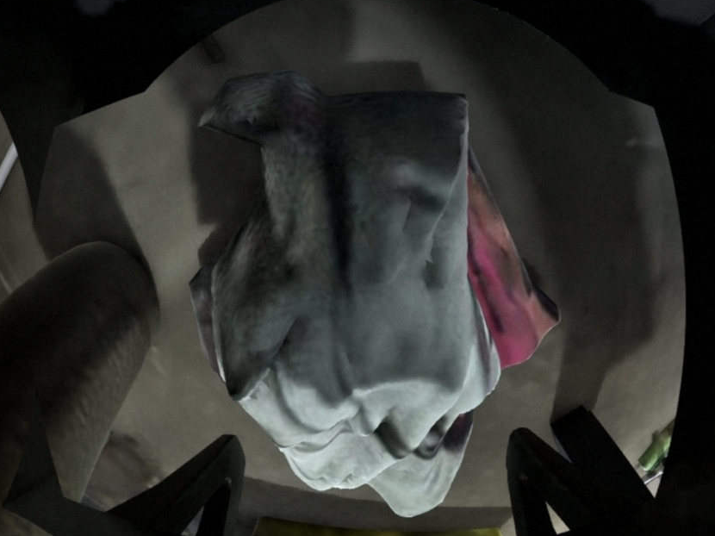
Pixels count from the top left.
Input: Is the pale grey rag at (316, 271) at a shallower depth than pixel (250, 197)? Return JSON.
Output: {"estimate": true}
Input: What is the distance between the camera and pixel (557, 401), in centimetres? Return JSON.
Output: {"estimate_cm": 24.4}
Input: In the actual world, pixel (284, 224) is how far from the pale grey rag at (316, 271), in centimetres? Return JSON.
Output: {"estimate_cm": 2.0}
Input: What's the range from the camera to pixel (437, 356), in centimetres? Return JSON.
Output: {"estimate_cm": 11.1}
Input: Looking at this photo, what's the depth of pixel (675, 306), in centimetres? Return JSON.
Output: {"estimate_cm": 21.6}
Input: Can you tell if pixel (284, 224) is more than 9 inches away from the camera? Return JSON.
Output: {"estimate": false}
